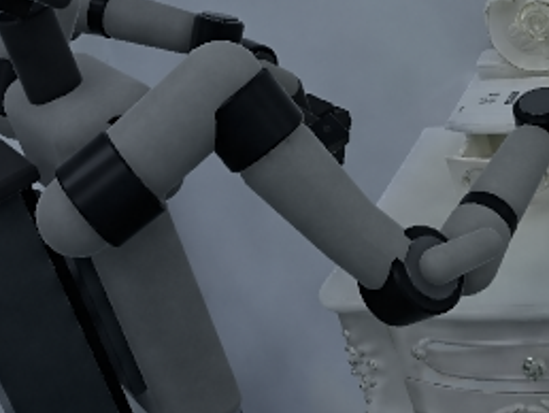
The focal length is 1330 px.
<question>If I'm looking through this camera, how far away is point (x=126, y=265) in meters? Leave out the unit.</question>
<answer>1.36</answer>
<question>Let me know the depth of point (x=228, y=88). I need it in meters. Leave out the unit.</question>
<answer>1.20</answer>
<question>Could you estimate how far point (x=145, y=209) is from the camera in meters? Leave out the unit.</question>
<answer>1.22</answer>
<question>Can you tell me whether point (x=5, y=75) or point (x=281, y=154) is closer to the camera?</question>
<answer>point (x=281, y=154)</answer>
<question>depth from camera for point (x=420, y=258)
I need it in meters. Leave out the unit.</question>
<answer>1.27</answer>
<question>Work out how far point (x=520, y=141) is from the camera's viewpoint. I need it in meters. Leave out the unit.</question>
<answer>1.42</answer>
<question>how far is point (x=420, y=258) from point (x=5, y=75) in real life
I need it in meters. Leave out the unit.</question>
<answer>0.50</answer>
